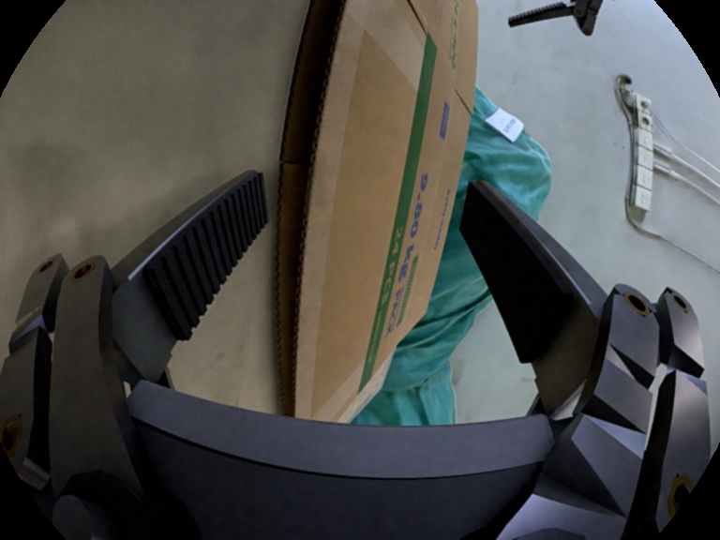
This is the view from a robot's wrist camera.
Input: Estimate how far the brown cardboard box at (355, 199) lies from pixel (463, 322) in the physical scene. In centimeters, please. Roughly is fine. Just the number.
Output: 75
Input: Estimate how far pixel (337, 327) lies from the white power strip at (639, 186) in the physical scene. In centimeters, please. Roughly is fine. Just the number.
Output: 128
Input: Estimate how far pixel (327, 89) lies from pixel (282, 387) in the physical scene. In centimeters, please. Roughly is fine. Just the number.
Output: 20
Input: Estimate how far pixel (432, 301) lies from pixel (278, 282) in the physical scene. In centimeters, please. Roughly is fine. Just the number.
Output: 60
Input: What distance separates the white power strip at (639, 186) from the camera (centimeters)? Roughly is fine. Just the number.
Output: 65
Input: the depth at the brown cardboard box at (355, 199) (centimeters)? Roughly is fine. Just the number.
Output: 18
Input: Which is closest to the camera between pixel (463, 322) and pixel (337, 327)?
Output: pixel (337, 327)
